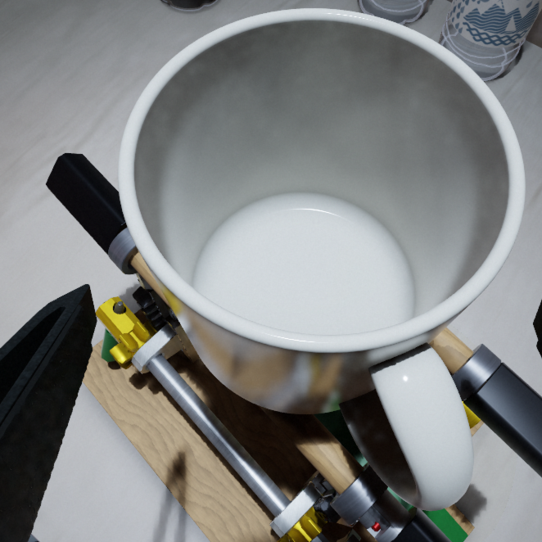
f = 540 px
- What depth does the camera see the shaft located at [223, 443] at? I need it in millimetres. Format: JSON
- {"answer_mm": 266}
- What depth does the camera see the white mug at? I need it in millimetres. Format: JSON
- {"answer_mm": 211}
- How about the white mug, does it exceed 42 millimetres across? Format: JSON
- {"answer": true}
- What's the overall length of the white mug? I need it in millimetres. Format: JSON
- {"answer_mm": 110}
